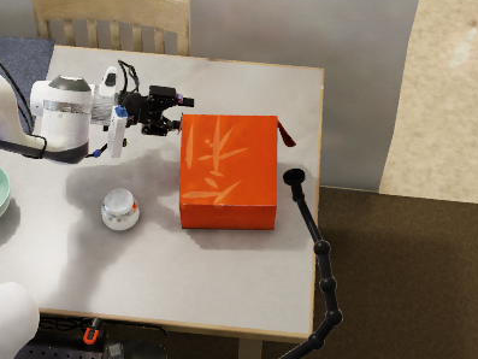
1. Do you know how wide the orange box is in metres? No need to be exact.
Approx. 0.2 m.
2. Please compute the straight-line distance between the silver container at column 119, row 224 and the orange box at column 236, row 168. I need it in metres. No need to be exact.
Approx. 0.3 m.
